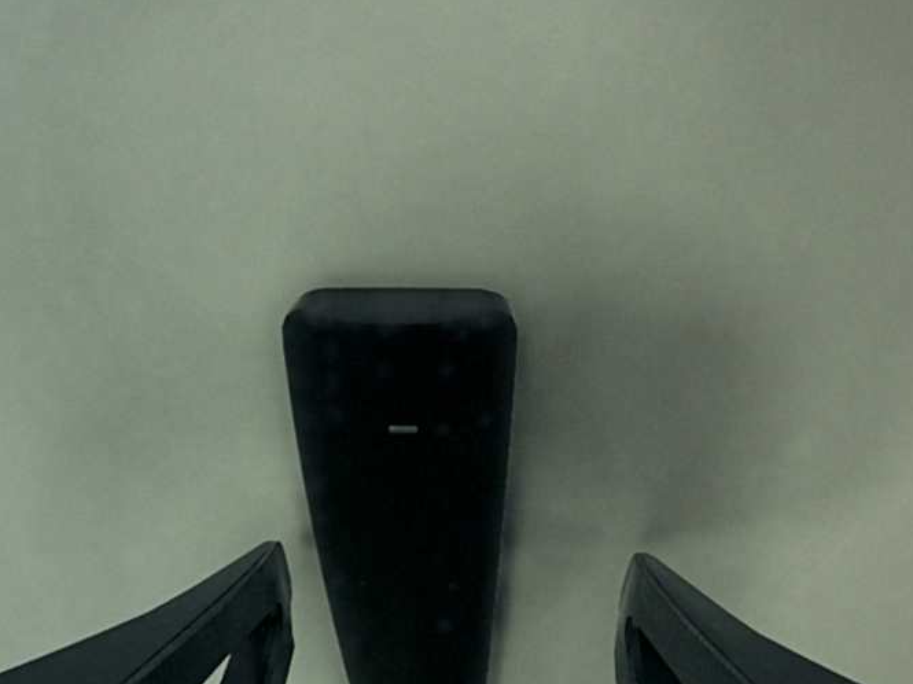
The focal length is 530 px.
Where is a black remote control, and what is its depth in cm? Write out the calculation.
Pixel: (391, 544)
Edge pixels: (311, 528), (503, 528)
Size in the image = 503 - 311 = 192 px
Physical size: about 3.4 cm
Depth = focal length * physical size / size in the image = 530 * 3.4 / 192 = 9.4 cm
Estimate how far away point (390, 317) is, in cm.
7.1
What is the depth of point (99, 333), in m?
0.084
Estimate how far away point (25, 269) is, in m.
0.078
